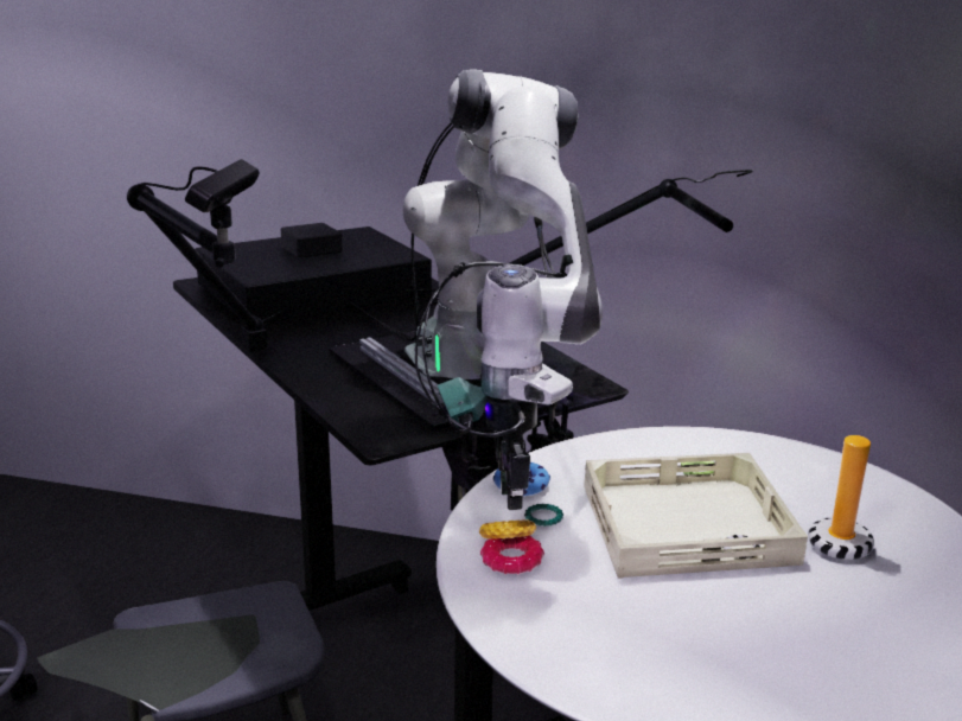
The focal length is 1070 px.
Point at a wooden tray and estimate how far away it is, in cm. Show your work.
Pixel: (707, 508)
Opposite edges: (596, 519), (786, 506)
Size in the image = √((786 − 596)² + (519 − 506)²) = 190 px
Actual size ≈ 31.0 cm
Depth = focal length × actual size ÷ size in the image = 1070 × 31.0 ÷ 190 = 174.6 cm
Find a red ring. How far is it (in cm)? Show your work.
Pixel: (534, 546)
Opposite edges: (482, 558), (544, 552)
Size in the image = √((544 − 482)² + (558 − 552)²) = 62 px
Actual size ≈ 9.4 cm
Depth = focal length × actual size ÷ size in the image = 1070 × 9.4 ÷ 62 = 162.2 cm
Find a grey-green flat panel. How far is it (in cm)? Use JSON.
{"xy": [148, 670], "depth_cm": 225.0}
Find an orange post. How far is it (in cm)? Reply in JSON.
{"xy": [832, 535], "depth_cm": 171.0}
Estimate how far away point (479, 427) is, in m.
1.994
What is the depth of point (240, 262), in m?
2.584
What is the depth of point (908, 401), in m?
3.139
